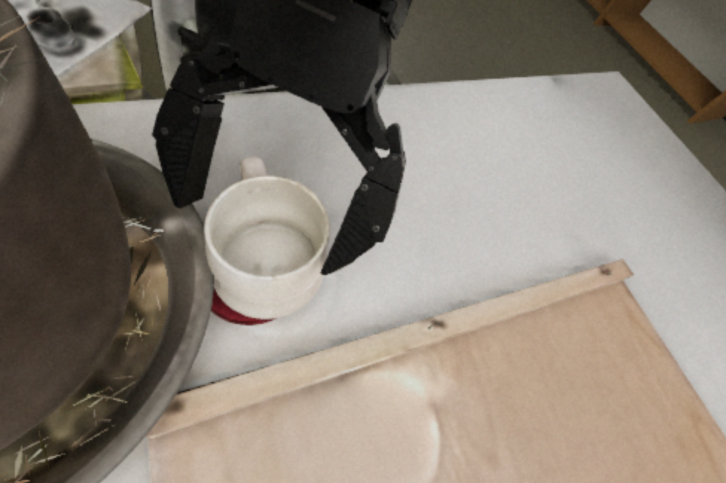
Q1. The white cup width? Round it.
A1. A gripper closing on the white cup needs an opening of about 11 cm.

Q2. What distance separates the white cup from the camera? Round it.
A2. Looking through the camera, the white cup is about 33 cm away.

